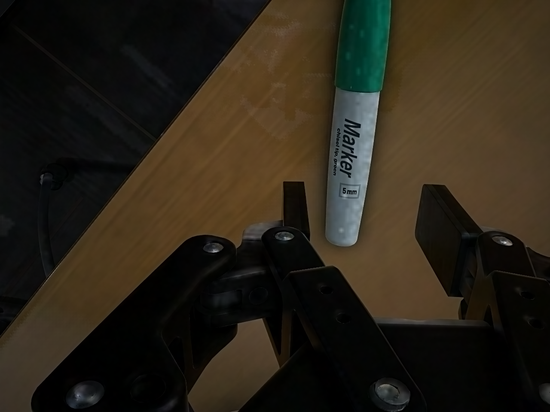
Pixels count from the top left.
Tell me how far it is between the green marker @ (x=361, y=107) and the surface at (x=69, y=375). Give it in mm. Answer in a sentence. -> The segment joining the green marker @ (x=361, y=107) and the surface at (x=69, y=375) has a length of 174 millimeters.
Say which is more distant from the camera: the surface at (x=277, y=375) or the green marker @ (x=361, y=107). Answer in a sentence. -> Between the surface at (x=277, y=375) and the green marker @ (x=361, y=107), the greater distance from the camera belongs to the green marker @ (x=361, y=107).
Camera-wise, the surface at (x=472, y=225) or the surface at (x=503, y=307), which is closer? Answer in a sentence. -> When the surface at (x=472, y=225) and the surface at (x=503, y=307) are compared by distance to the camera, the closer is the surface at (x=503, y=307).
